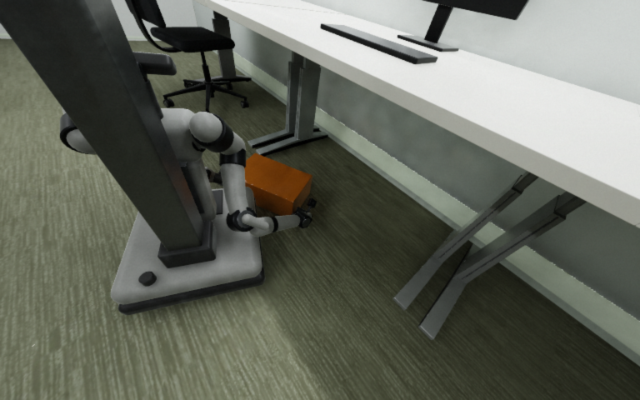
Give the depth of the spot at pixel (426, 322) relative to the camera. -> about 87.3cm
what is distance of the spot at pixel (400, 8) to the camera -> about 110.8cm
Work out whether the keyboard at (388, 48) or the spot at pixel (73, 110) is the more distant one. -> the keyboard at (388, 48)
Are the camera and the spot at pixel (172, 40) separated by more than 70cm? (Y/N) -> Y
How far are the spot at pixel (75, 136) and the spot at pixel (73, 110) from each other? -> about 22.9cm
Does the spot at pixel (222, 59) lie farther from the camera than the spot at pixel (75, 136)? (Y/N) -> Y
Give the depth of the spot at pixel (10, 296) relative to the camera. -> about 75.9cm
